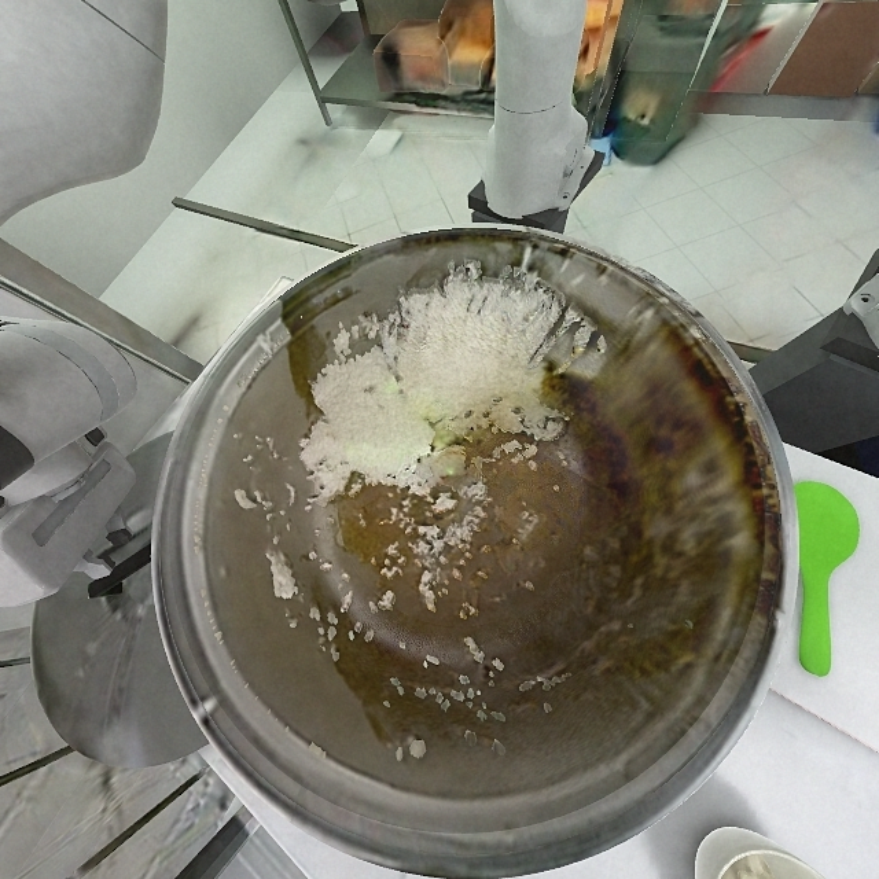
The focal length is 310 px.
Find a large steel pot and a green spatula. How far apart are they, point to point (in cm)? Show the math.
Large steel pot: at (488, 459), depth: about 42.2 cm
Green spatula: at (820, 555), depth: about 34.8 cm
Gap across the image: about 37.7 cm
Depth gap = 42.2 - 34.8 = 7.4 cm
Total distance = sqrt(gap across the image^2 + depth gap^2) = sqrt(37.7^2 + 7.4^2) = 38.4 cm
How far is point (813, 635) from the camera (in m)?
0.322
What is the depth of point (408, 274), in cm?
35.1
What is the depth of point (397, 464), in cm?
43.2
